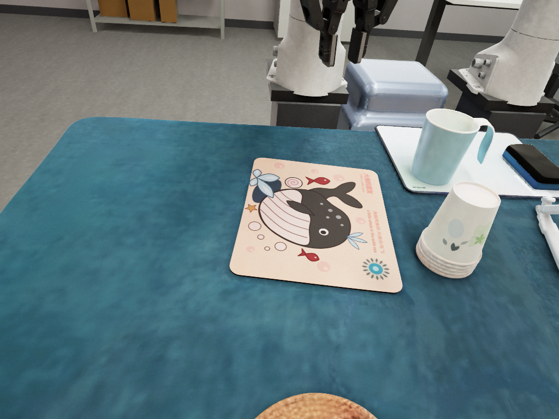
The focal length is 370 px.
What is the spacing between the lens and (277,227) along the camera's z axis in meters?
0.486

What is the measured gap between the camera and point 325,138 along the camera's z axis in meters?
0.688

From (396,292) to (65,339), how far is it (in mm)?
343

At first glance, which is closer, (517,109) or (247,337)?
(247,337)

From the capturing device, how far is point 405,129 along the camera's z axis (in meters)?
0.738

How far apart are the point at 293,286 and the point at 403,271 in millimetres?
138

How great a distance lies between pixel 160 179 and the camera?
55.1cm

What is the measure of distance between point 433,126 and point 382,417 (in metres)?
0.396

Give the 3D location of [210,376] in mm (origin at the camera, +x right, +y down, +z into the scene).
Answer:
(-62, 150, 331)

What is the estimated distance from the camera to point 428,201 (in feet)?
1.852

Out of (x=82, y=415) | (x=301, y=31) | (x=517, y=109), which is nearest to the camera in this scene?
(x=82, y=415)

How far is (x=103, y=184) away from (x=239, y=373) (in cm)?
34.4

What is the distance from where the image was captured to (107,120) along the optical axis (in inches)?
26.48

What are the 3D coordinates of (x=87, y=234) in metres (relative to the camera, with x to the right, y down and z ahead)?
(-0.235, 0.031, 0.452)

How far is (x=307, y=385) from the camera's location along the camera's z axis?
1.090ft

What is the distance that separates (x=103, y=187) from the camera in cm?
52.4

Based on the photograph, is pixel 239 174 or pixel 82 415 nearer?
pixel 82 415
